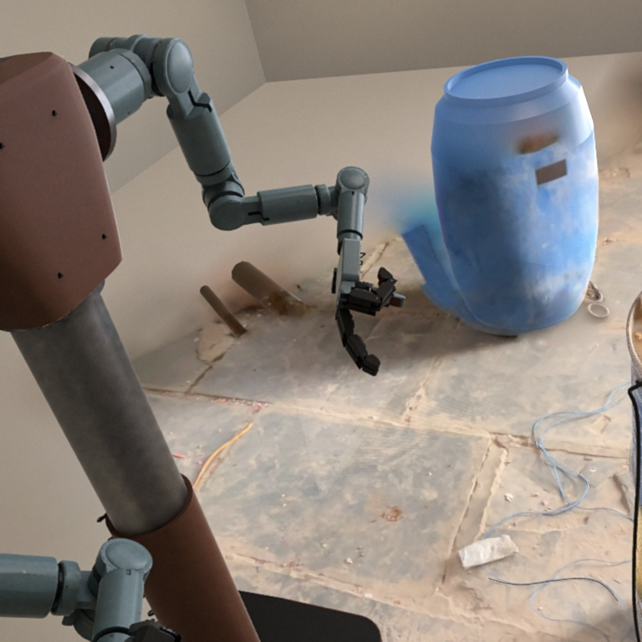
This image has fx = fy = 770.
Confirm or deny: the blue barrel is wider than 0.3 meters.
Yes.
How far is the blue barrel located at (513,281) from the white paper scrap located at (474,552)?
1.03 meters.
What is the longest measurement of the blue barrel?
1.00 meters.
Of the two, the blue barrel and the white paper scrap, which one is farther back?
The blue barrel.
